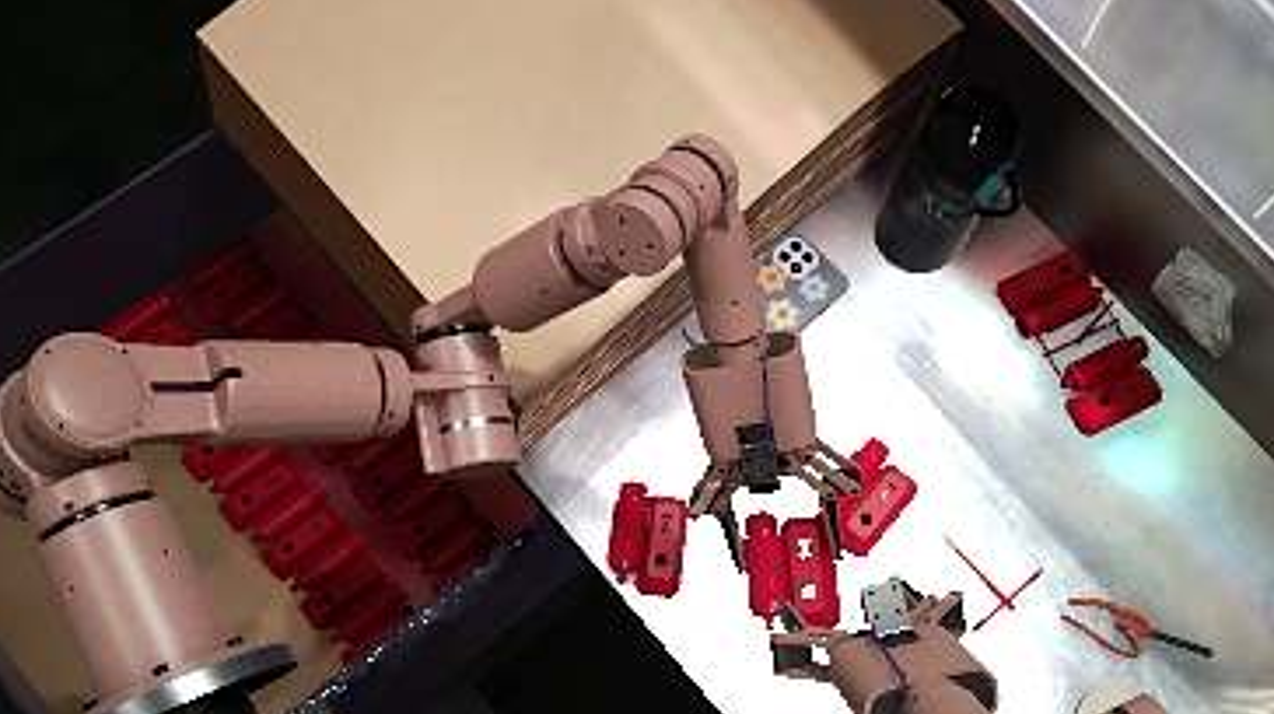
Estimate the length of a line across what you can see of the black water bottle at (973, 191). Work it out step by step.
True size: about 11.3 cm
Edge pixels: (903, 159), (1017, 212)
Apparent size = sqrt((1017 - 903)^2 + (212 - 159)^2) = 126 px
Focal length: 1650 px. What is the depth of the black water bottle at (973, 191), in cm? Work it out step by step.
Distance from the camera = focal length * true size / apparent size = 1650 * 11.3 / 126 = 148.0 cm
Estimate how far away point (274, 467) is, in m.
1.779
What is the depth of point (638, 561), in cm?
146.3
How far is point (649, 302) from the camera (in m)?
1.410
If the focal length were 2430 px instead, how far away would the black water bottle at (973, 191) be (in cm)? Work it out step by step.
Distance from the camera = focal length * true size / apparent size = 2430 * 11.3 / 126 = 217.9 cm
